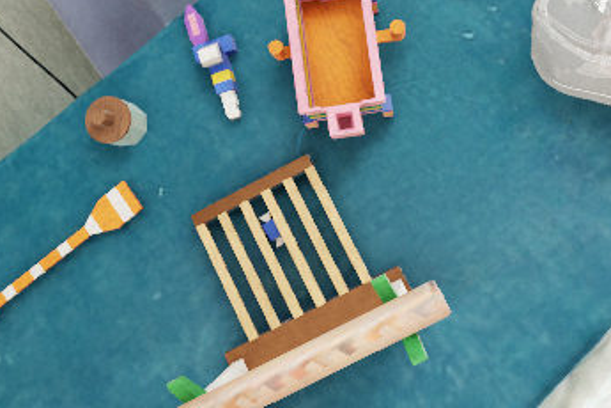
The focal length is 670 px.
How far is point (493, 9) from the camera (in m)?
0.705
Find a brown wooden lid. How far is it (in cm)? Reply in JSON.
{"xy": [105, 119], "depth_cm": 68.4}
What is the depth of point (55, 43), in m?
1.603
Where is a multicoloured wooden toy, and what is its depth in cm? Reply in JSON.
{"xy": [332, 62], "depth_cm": 68.5}
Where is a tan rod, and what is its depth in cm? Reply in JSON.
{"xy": [254, 385], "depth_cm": 51.1}
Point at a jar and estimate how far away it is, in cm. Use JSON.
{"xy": [140, 119], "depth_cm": 73.8}
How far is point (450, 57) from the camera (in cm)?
70.7
